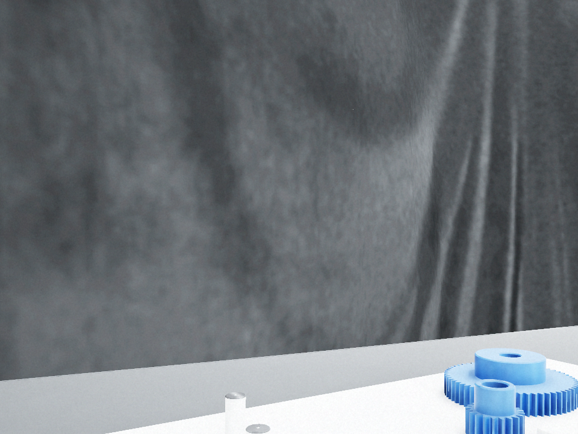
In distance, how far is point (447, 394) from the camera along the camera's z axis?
284 millimetres

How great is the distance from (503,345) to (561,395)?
20.4cm

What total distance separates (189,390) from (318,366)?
9.3 cm

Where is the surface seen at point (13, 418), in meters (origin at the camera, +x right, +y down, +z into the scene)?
(-0.127, 0.093, 0.283)

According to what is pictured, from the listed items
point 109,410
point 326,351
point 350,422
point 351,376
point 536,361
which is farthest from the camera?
point 326,351

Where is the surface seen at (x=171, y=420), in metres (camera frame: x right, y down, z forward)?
(-0.054, 0.094, 0.279)

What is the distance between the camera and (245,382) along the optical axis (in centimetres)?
34.6

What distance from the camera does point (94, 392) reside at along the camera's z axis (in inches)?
12.83

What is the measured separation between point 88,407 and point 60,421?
0.02 metres

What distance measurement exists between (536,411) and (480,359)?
0.04 m

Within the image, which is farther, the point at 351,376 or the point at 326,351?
the point at 326,351

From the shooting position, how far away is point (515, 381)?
0.27 metres

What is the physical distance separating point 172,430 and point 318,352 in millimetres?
200

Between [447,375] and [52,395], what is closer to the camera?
[447,375]

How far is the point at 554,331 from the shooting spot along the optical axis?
20.23 inches

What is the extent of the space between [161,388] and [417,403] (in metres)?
0.14

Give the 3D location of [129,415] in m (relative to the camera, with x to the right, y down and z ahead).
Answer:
(-0.076, 0.094, 0.287)

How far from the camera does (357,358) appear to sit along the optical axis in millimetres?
407

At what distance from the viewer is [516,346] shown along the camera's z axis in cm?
44.8

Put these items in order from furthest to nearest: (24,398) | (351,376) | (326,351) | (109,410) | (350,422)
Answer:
1. (326,351)
2. (351,376)
3. (24,398)
4. (109,410)
5. (350,422)

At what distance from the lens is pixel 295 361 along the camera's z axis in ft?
1.31

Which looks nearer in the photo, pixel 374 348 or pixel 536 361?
pixel 536 361

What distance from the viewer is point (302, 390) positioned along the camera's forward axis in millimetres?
329
